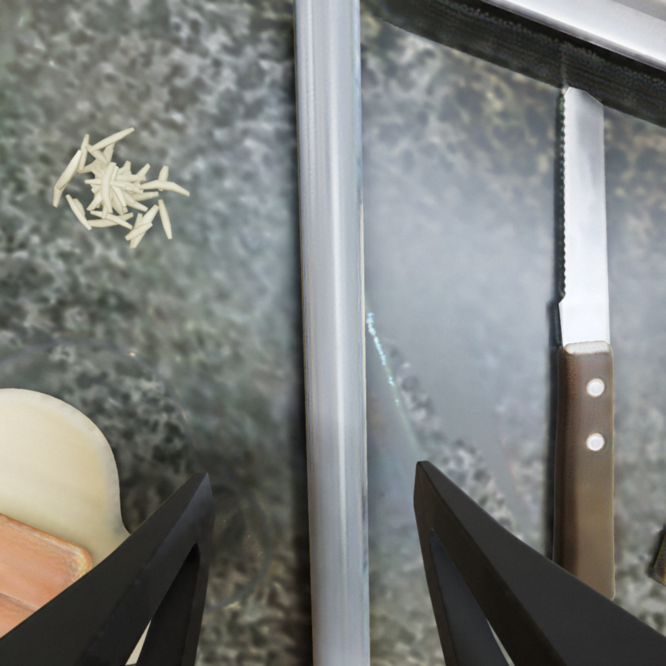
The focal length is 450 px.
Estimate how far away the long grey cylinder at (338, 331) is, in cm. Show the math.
Real size ≈ 2.3 cm
Endpoints: (303, 333), (364, 331)
Size in the image = √((364 - 303)² + (333 - 331)²) = 61 px
Distance from the camera = focal length · real size / size in the image = 450 · 2.3 / 61 = 17.0 cm
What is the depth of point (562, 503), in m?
0.18
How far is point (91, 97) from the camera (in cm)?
16.9
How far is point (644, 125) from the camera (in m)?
0.18
